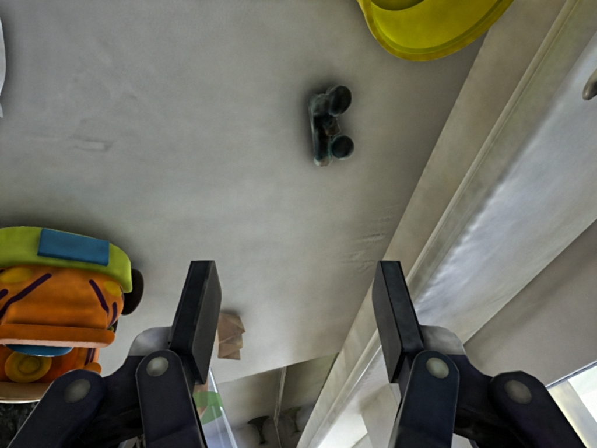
The Euclidean distance from the surface at (118, 141) to the surface at (279, 209) measures 10 centimeters.
From the look of it, the surface at (406, 27) is 15 centimeters from the camera.
In this image, the depth of the surface at (384, 170) is roughly 24 centimeters.
The actual distance between the surface at (469, 413) and the surface at (35, 2) is close to 18 centimeters.
The surface at (118, 141) is at a depth of 17 centimeters.
Of the two, the surface at (279, 209) and the surface at (35, 2), the one nearest the camera is the surface at (35, 2).
The distance from the camera to the surface at (469, 413) is 10 centimeters.
